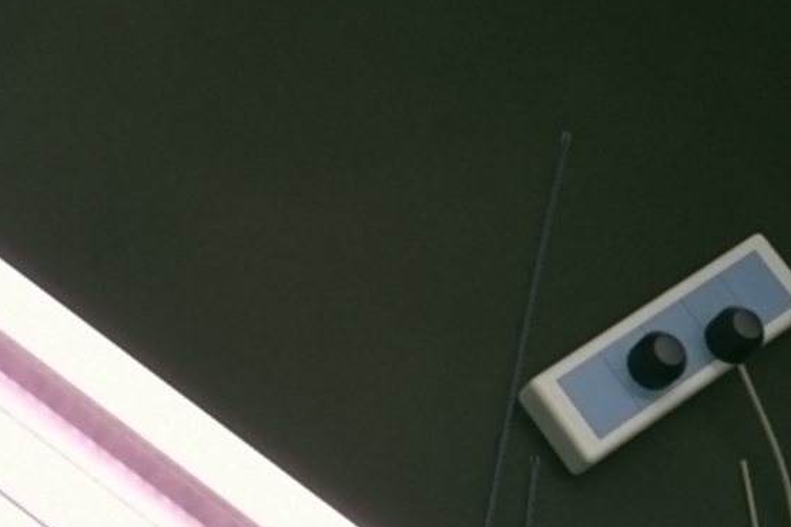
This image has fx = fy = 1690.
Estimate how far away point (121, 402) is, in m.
0.348
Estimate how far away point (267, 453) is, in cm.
120.5
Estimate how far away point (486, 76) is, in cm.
141.8
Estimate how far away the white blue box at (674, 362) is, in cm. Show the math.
True size ≈ 7.6 cm
Endpoints: (638, 309), (695, 392)
Apparent size = √((695 − 638)² + (392 − 309)²) = 101 px
Depth = focal length × true size / apparent size = 1690 × 7.6 / 101 = 127.2 cm
